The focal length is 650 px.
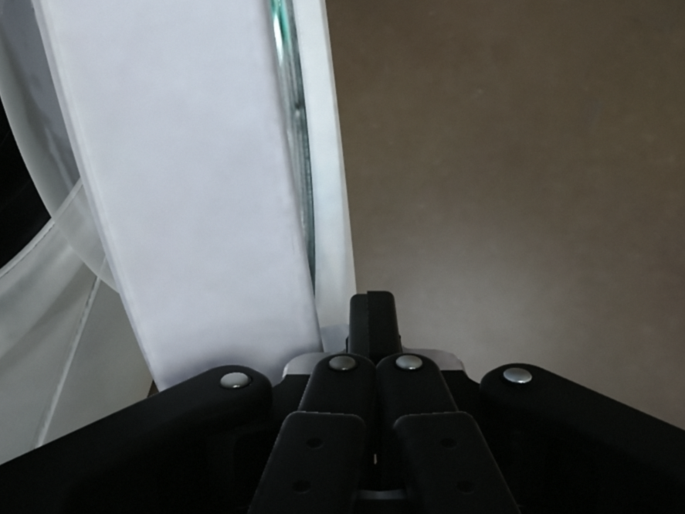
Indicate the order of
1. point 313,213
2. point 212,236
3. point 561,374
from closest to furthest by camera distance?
1. point 212,236
2. point 313,213
3. point 561,374

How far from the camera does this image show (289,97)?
52.8 centimetres

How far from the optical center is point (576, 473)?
0.110 meters

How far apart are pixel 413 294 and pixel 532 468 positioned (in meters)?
0.784

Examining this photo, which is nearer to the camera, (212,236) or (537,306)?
(212,236)

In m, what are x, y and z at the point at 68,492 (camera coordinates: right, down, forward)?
(-0.036, 0.031, 0.086)

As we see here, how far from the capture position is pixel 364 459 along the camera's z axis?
3.77 inches

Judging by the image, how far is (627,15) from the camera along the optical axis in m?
0.918

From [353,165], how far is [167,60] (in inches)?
31.63

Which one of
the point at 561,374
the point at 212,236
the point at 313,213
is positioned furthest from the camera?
the point at 561,374

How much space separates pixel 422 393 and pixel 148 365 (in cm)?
8.1

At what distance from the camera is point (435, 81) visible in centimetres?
92.2

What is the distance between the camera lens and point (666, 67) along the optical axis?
2.976ft

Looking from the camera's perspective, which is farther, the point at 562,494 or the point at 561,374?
the point at 561,374

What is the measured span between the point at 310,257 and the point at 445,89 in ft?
1.759

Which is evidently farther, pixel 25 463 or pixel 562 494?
pixel 562 494

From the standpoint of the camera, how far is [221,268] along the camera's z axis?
0.137m

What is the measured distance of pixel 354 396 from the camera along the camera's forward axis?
0.350 ft

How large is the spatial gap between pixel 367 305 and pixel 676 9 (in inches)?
38.35

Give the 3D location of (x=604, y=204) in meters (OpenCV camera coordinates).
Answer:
(0.365, -0.073, 0.891)

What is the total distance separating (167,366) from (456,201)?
787mm

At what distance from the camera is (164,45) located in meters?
0.117

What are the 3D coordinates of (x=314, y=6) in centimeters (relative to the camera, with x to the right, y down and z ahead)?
(-2.3, -20.8, 53.6)
